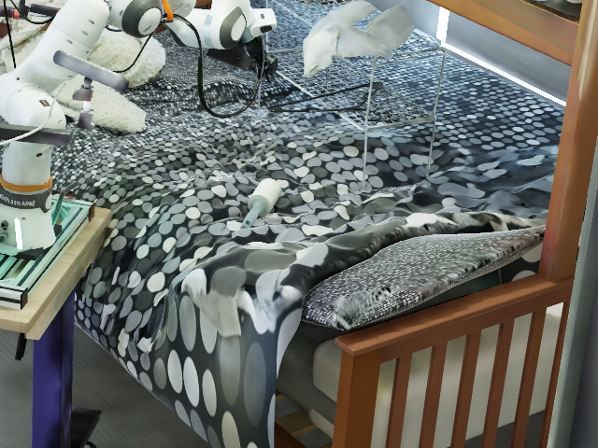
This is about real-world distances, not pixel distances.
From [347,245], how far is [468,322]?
1.017 ft

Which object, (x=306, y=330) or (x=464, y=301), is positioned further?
(x=306, y=330)

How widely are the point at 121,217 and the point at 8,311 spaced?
0.568 m

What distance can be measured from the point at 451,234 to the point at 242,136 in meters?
1.038

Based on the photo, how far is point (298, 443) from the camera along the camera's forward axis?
3573 millimetres

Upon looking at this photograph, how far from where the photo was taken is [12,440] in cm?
445.3

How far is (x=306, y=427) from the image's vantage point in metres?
3.690

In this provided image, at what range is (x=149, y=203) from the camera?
4100 millimetres

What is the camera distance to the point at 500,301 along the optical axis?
11.363 ft

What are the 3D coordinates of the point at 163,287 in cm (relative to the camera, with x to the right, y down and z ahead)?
(-32.8, 15.5, 388.0)

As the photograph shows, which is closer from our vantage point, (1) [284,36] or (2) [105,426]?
(2) [105,426]

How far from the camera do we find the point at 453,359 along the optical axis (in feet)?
11.711

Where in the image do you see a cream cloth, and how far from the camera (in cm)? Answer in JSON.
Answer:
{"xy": [374, 43], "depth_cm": 414.7}

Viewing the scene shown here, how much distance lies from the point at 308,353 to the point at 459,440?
0.391 m

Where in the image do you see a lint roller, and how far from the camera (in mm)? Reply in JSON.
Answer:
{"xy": [265, 191], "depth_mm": 4100}

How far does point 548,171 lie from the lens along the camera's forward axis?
14.485 ft

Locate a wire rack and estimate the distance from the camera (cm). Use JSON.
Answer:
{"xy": [410, 122], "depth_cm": 432.5}

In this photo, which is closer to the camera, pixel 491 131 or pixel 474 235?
pixel 474 235

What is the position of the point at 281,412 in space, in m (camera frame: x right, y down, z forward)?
(-0.050, 0.549, 4.686)

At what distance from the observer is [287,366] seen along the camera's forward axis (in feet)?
12.135
